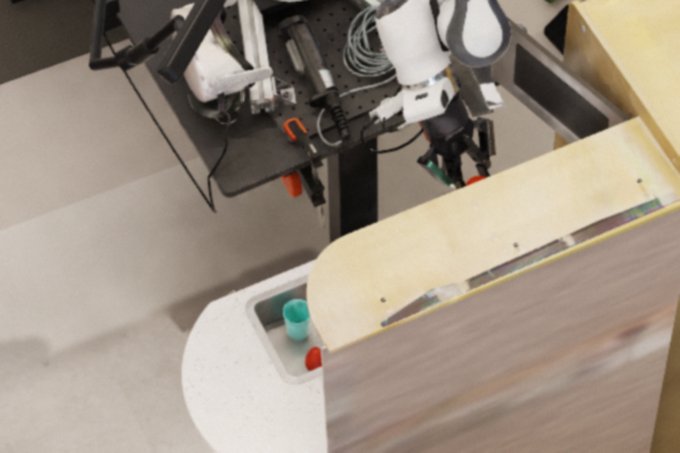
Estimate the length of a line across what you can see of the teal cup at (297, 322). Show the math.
Actual span ≈ 7.0 cm
Opposite edges: (293, 299), (301, 338)
Span in the image = √((301 − 293)² + (338 − 299)²) = 40 px
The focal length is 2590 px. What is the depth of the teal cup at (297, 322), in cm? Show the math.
Depth = focal length × actual span / span in the image = 2590 × 7.0 / 40 = 453.2 cm
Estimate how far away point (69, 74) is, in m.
5.372
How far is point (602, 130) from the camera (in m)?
4.028
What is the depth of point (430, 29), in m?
4.016
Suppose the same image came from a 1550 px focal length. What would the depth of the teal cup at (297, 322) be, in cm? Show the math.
Depth = focal length × actual span / span in the image = 1550 × 7.0 / 40 = 271.2 cm
